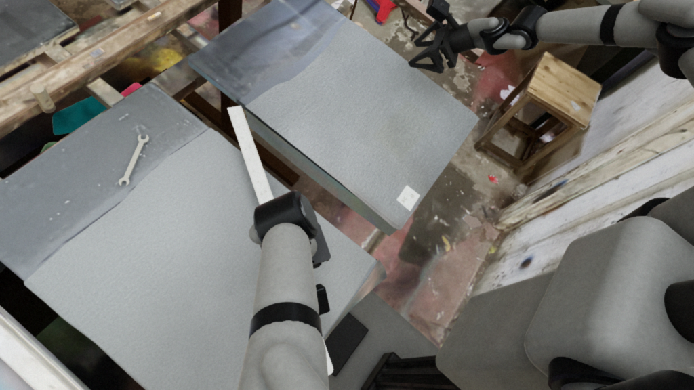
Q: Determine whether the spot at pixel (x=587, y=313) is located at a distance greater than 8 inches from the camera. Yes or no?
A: yes
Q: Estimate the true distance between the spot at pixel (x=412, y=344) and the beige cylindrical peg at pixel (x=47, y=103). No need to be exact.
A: 51 inches
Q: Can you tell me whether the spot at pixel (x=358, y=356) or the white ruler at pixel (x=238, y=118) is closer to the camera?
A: the white ruler at pixel (x=238, y=118)
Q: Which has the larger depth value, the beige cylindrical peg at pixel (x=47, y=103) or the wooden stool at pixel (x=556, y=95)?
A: the wooden stool
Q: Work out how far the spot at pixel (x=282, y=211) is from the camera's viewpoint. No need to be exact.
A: 18 inches
